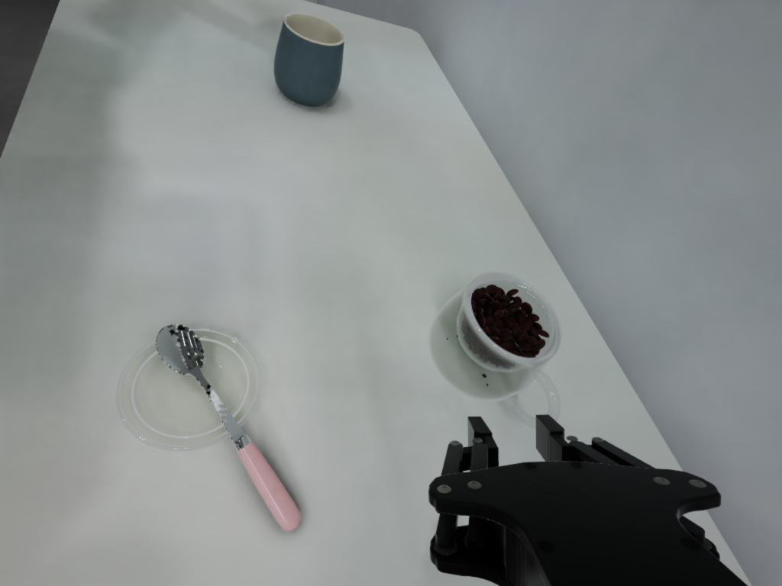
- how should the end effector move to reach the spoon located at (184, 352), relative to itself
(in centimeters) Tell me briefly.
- It needs 20.6 centimeters to the left, 2.2 centimeters up and 8.8 centimeters forward.
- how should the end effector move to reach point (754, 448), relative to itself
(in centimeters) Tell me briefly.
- It needs 27.2 centimeters to the right, 8.2 centimeters down and 16.9 centimeters forward.
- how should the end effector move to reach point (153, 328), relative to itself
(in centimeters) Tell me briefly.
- It needs 24.7 centimeters to the left, 3.4 centimeters up and 12.0 centimeters forward.
